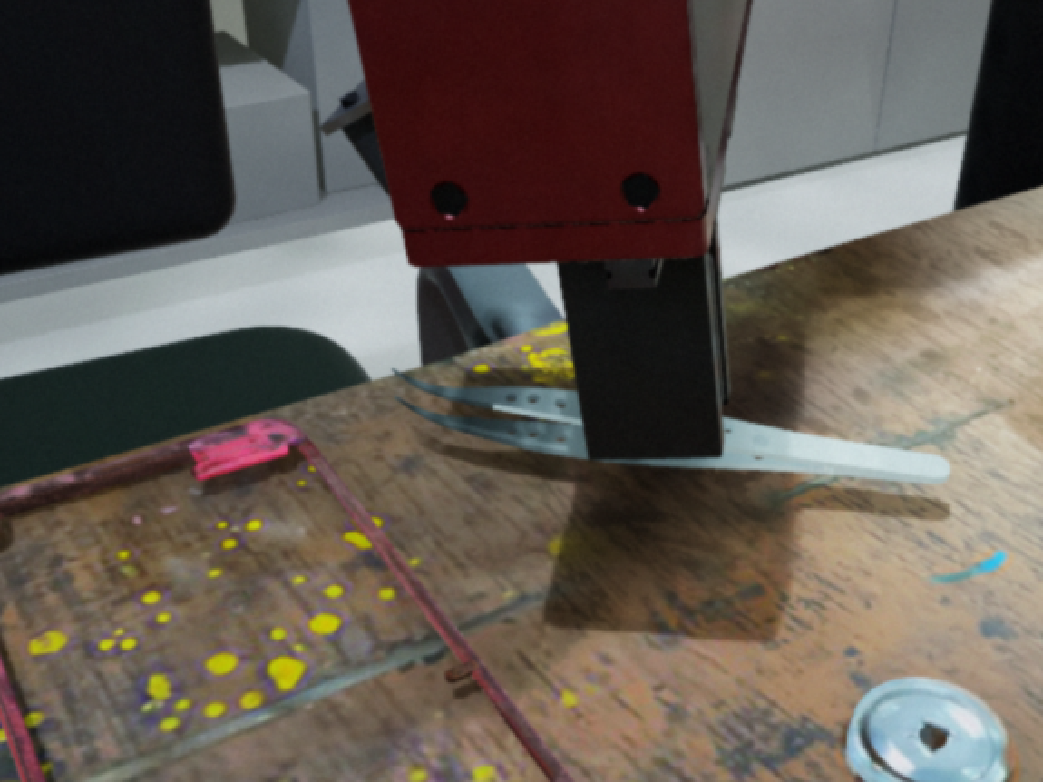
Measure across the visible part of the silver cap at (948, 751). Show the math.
Real size ≈ 2.9 cm
Edges: (851, 719), (1010, 772)
Size in the image = √((1010 − 851)² + (772 − 719)²) = 168 px
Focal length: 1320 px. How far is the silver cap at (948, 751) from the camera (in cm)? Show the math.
Distance = focal length × real size / size in the image = 1320 × 2.9 / 168 = 22.8 cm
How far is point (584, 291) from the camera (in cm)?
25.6
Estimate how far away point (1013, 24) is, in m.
0.566
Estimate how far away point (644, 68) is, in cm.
17.0
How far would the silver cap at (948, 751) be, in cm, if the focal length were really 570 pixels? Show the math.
Distance = focal length × real size / size in the image = 570 × 2.9 / 168 = 9.8 cm
